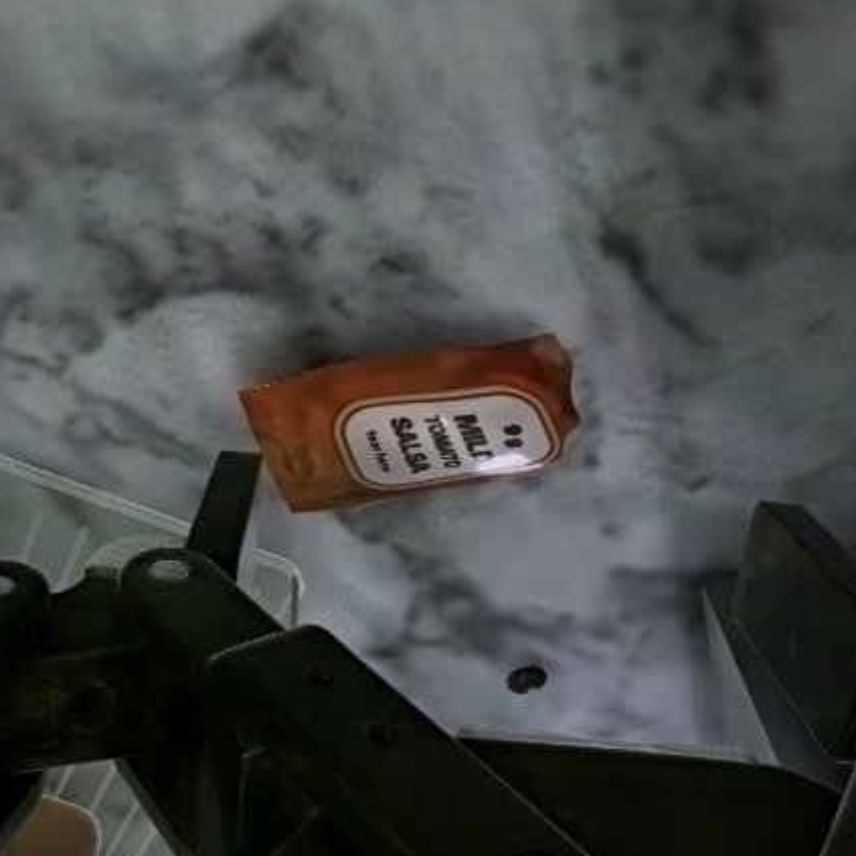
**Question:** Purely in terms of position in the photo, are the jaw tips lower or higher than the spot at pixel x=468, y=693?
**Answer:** The jaw tips are higher in the photo.

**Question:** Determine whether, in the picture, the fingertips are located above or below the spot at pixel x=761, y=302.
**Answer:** The fingertips appear below the spot at pixel x=761, y=302 in the picture.

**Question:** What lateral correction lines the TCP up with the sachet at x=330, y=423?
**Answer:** Maybe 0.028 meters to the left.

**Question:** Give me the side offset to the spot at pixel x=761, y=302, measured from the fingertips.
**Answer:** Something like 0.052 meters to the right.

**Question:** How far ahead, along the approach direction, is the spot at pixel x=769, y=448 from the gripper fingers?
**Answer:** About 0.032 meters, forward only.

